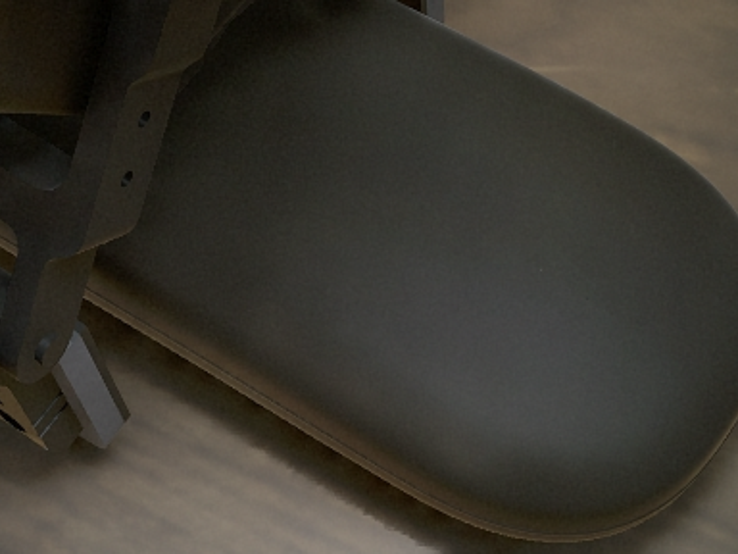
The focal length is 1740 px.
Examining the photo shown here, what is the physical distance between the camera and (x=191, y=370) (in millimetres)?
296

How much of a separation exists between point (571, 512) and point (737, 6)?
0.380 ft

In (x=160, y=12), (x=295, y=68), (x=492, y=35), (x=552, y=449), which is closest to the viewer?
(x=160, y=12)

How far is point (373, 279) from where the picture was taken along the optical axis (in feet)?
0.857

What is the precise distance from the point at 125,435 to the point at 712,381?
98 mm

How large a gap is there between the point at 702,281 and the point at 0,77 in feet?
0.373

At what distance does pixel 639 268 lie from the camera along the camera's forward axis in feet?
0.863

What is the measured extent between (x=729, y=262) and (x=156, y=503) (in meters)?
0.100

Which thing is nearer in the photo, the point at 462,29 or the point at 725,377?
the point at 725,377

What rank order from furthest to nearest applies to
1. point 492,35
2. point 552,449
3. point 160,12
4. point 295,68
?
point 492,35 → point 295,68 → point 552,449 → point 160,12

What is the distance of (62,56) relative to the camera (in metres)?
0.212

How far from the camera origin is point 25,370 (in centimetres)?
24.2

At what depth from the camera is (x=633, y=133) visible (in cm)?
27.7

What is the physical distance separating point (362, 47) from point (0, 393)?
8.0cm

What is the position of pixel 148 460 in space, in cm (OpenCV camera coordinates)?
(-3.7, 3.1, 28.9)

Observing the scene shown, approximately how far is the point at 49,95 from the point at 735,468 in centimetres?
13.1

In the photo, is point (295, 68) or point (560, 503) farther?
point (295, 68)

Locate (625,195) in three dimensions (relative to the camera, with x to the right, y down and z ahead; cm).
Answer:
(4.0, -1.3, 26.9)

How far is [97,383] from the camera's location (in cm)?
26.6

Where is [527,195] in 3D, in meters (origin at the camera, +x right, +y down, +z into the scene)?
(0.024, -0.013, 0.268)

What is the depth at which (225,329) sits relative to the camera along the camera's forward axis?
26.5cm

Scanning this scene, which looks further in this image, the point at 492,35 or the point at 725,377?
the point at 492,35

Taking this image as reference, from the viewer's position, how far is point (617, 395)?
25.5 centimetres
